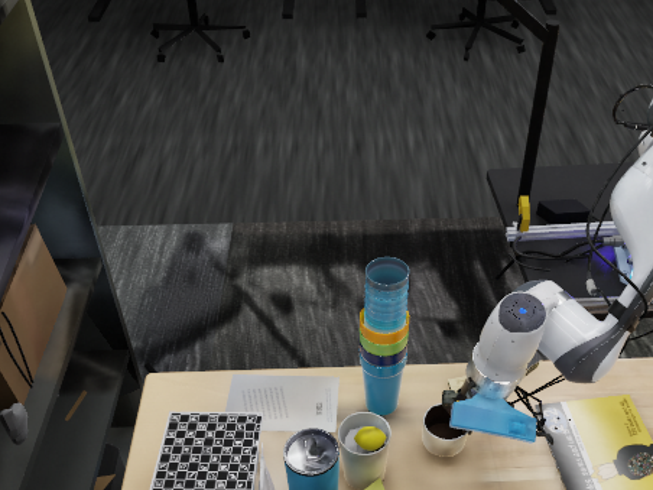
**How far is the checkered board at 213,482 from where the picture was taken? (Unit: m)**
Its depth is about 1.28 m.

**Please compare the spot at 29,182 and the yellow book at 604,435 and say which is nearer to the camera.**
The yellow book at 604,435 is nearer.

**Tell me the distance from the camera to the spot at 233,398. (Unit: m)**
The depth is 1.54 m.

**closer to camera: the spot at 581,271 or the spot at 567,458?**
The spot at 567,458 is closest.

